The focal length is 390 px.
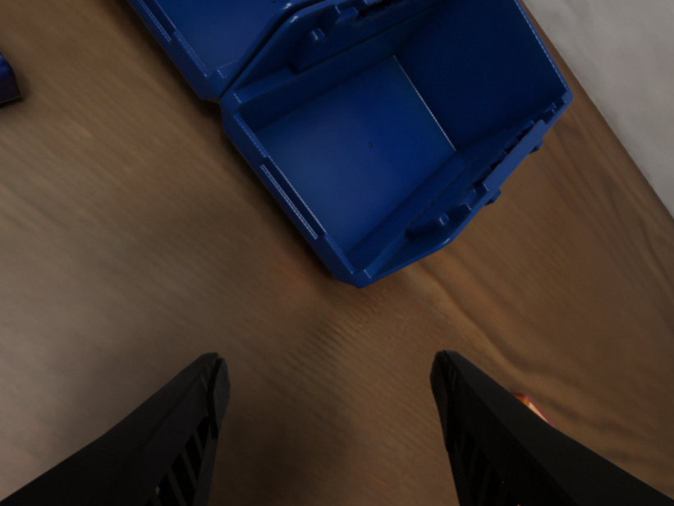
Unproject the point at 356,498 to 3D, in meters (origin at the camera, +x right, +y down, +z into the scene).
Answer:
(0.010, 0.123, 0.194)

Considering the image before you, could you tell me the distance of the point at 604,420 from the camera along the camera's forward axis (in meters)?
0.321

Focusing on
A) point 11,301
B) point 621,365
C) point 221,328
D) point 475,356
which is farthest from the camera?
point 621,365

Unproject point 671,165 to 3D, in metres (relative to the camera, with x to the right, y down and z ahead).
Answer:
(0.385, -0.100, 0.449)

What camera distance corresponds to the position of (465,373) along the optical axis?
0.083 meters

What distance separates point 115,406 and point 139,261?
0.058 m

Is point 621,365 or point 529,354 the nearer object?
point 529,354

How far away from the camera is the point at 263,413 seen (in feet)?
0.587

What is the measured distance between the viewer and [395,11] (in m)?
0.186

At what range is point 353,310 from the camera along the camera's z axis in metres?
0.216

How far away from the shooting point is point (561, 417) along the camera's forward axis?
0.292m

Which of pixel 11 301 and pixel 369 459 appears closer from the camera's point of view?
pixel 11 301

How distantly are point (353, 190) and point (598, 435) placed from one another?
11.21 inches

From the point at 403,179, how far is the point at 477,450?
0.197m

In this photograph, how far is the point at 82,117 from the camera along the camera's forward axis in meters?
0.165

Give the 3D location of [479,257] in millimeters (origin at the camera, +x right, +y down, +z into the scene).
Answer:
(103, 3, 281)

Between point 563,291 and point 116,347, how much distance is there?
33.0cm

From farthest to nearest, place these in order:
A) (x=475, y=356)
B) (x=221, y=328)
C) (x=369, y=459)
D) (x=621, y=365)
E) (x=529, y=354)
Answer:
(x=621, y=365), (x=529, y=354), (x=475, y=356), (x=369, y=459), (x=221, y=328)

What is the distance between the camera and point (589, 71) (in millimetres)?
418

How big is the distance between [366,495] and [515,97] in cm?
24.3

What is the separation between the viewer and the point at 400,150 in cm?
25.6

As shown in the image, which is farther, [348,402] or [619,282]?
[619,282]

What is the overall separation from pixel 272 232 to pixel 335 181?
50 millimetres
